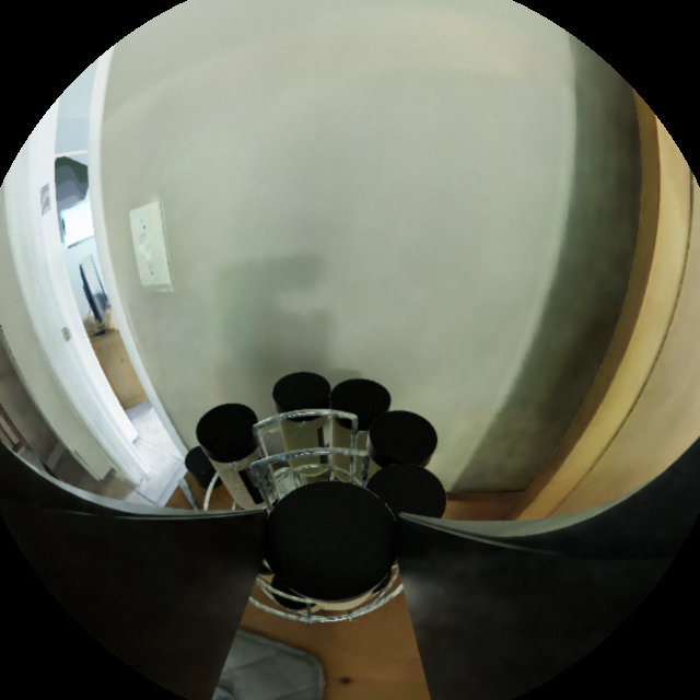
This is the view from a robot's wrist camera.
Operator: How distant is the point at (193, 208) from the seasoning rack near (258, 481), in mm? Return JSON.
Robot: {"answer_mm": 263}
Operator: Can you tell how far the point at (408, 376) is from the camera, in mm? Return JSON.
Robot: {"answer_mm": 272}
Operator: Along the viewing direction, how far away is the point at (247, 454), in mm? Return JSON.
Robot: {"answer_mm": 153}
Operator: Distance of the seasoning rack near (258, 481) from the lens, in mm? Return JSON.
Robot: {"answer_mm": 121}
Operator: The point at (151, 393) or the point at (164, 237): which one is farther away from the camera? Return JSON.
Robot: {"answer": "point at (151, 393)"}
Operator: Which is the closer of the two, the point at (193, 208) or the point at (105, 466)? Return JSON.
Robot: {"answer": "point at (193, 208)"}
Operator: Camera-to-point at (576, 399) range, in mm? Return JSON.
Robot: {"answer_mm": 241}
